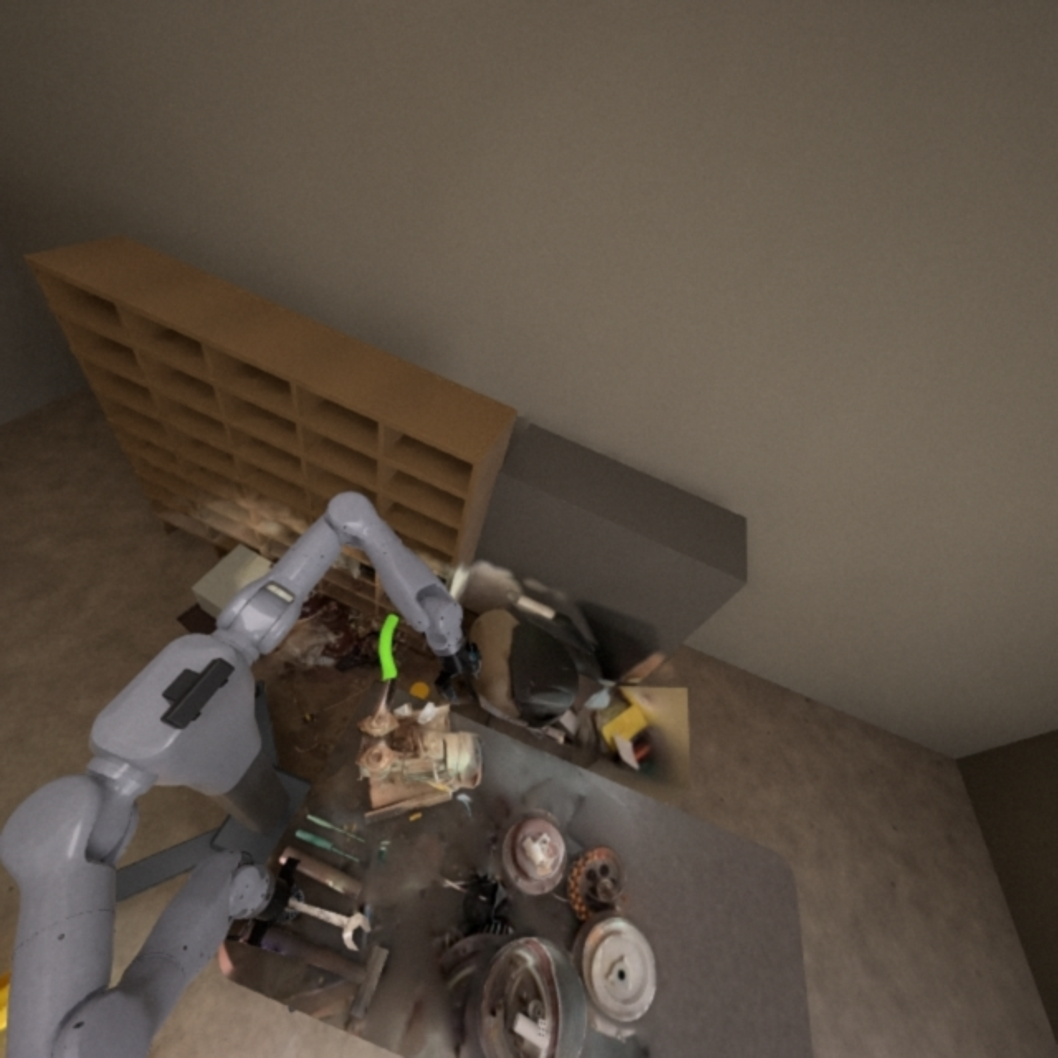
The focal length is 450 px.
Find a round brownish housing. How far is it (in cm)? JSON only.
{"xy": [528, 870], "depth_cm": 111.8}
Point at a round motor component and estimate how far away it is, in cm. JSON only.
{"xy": [602, 886], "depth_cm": 115.7}
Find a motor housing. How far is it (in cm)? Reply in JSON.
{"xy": [615, 962], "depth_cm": 106.3}
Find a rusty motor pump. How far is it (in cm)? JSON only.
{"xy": [427, 772], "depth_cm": 112.6}
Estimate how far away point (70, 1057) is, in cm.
48.1
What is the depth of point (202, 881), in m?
0.75
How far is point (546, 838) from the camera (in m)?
1.17
